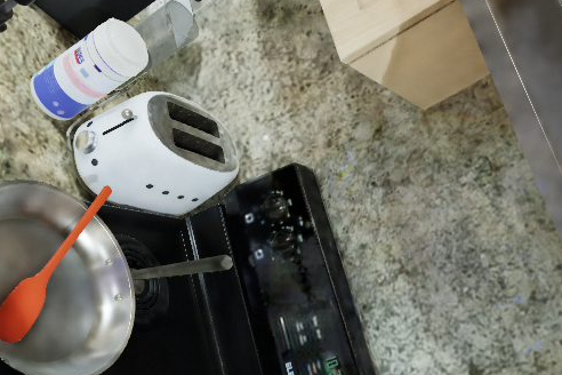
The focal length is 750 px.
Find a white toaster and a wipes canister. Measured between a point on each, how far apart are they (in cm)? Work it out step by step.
White toaster: at (150, 169), depth ≈ 134.7 cm
Wipes canister: at (119, 62), depth ≈ 131.6 cm
Difference in the image plane ≈ 19.4 cm
Depth difference = 134.7 - 131.6 = 3.1 cm
Straight-line distance = sqrt(difference in the image plane^2 + depth difference^2) = sqrt(19.4^2 + 3.1^2) = 19.6 cm
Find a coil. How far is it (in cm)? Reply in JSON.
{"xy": [157, 286], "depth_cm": 133.9}
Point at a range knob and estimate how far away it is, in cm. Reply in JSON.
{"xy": [274, 205], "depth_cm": 136.5}
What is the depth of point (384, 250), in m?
1.349
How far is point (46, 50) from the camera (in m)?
1.477
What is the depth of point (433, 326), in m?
1.273
